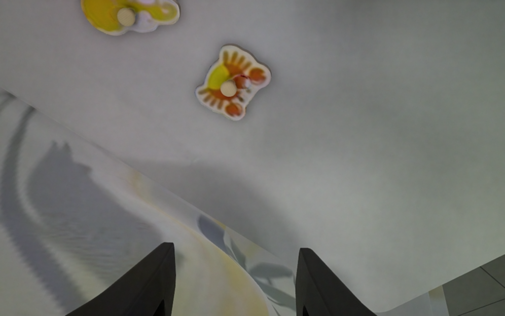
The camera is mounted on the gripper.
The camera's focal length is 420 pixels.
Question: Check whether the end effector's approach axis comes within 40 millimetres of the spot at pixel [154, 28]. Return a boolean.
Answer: False

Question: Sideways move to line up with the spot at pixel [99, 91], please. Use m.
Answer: Probably 0.123 metres to the left.

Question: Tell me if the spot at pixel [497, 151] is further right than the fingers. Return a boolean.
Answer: True

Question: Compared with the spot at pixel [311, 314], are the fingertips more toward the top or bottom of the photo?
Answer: The fingertips are nearer the top of the photo than the spot at pixel [311, 314].

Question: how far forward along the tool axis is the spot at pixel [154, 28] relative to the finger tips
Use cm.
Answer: Approximately 21.8 centimetres.

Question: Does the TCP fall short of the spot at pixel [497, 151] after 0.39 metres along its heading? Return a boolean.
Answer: False

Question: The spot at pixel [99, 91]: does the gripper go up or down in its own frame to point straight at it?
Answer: In the gripper frame, the vertical direction toward the spot at pixel [99, 91] is down.

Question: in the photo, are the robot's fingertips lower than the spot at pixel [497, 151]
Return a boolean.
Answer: True.

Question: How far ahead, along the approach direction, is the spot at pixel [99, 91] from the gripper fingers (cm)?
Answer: 24.0 centimetres in the pointing direction.

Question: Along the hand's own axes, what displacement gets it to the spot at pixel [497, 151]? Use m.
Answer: Move 0.190 metres to the right, 0.067 metres down and 0.200 metres forward.

